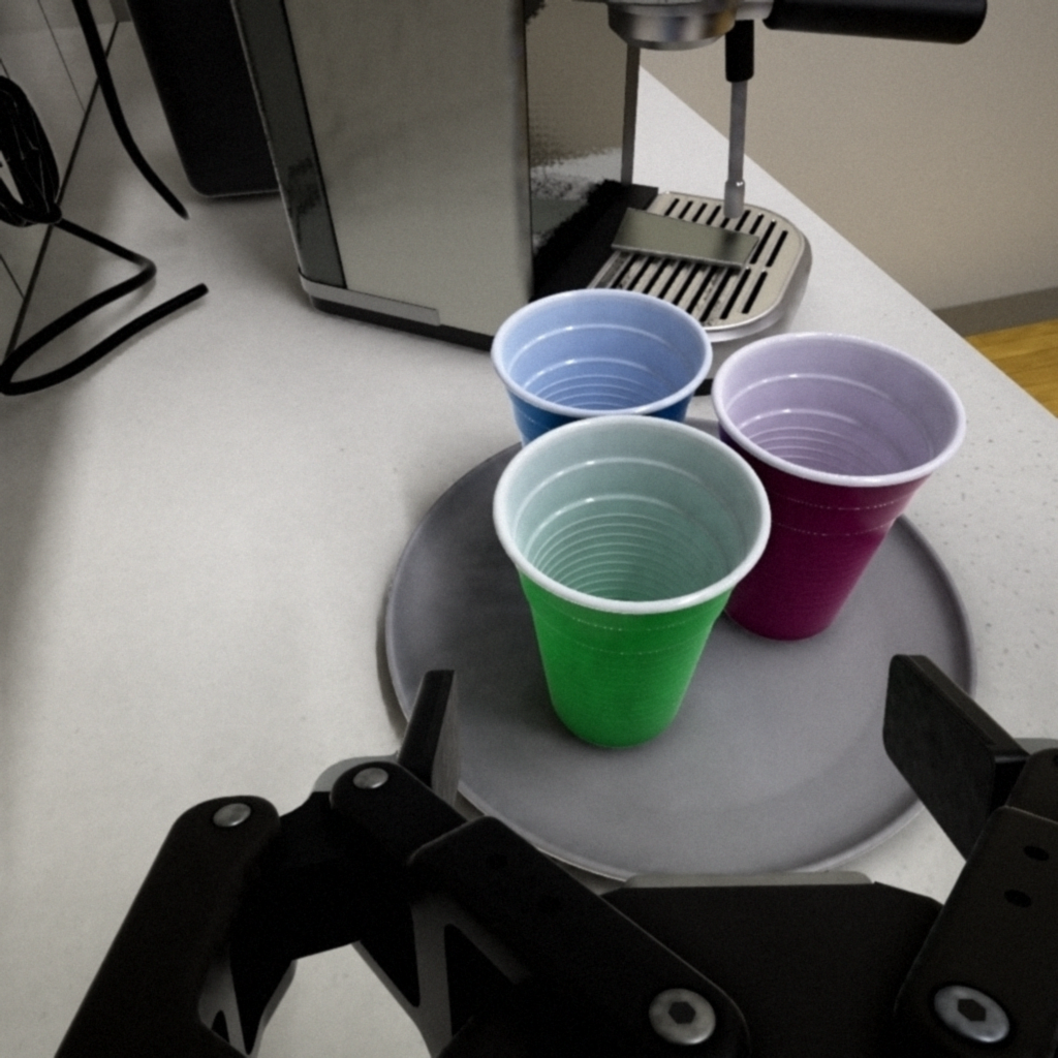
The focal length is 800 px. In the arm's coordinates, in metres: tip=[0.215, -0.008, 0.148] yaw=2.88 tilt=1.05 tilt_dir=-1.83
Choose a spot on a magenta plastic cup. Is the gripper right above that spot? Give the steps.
Magenta plastic cup: pixel (849, 404)
Spot straight below the gripper: (623, 920)
Offset right in the picture ~ 0.105 m
Offset up in the picture ~ 0.175 m
Picture right, in the arm's axes = (cos(yaw), sin(yaw)) = (cos(2.88), sin(2.88)) = (-0.966, 0.259)
Picture up, in the arm's axes = (-sin(yaw), cos(yaw)) = (-0.259, -0.966)
Move = offset right * picture right + offset up * picture up = 0.105 * (-0.966, 0.259) + 0.175 * (-0.259, -0.966) = (-0.147, -0.142) m
Goal = tip + move = (0.215, -0.008) + (-0.147, -0.142) = (0.068, -0.150) m
Distance to move = sqrt((-0.147)**2 + (-0.142)**2) = 0.204 m
Lined up (within 0.02 m)? 0.204 >= 0.02, so no
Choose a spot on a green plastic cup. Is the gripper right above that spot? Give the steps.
Green plastic cup: pixel (686, 524)
Spot straight below the gripper: (623, 920)
Offset right in the picture ~ 0.029 m
Offset up in the picture ~ 0.116 m
Picture right, in the arm's axes = (cos(yaw), sin(yaw)) = (cos(2.88), sin(2.88)) = (-0.966, 0.259)
Picture up, in the arm's axes = (-sin(yaw), cos(yaw)) = (-0.259, -0.966)
Move = offset right * picture right + offset up * picture up = 0.029 * (-0.966, 0.259) + 0.116 * (-0.259, -0.966) = (-0.058, -0.105) m
Goal = tip + move = (0.215, -0.008) + (-0.058, -0.105) = (0.157, -0.113) m
Distance to move = sqrt((-0.058)**2 + (-0.105)**2) = 0.120 m
Lined up (within 0.02 m)? 0.120 >= 0.02, so no
